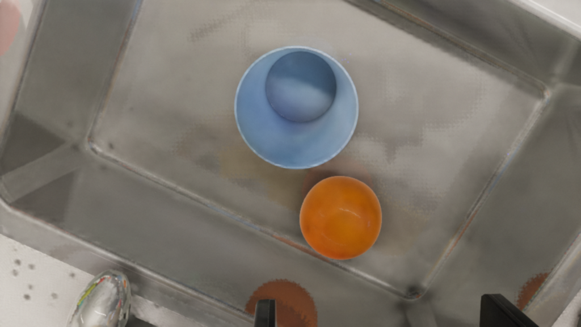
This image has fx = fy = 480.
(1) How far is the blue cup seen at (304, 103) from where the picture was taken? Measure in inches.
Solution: 9.8 inches
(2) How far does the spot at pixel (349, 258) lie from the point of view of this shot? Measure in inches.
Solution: 9.4 inches
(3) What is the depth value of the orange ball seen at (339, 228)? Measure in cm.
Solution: 22.9 centimeters
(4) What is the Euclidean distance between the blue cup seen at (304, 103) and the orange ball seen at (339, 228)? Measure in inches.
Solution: 2.7 inches
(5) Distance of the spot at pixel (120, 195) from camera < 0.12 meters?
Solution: Nope
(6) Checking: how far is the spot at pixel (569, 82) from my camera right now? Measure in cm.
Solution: 22.0 centimeters
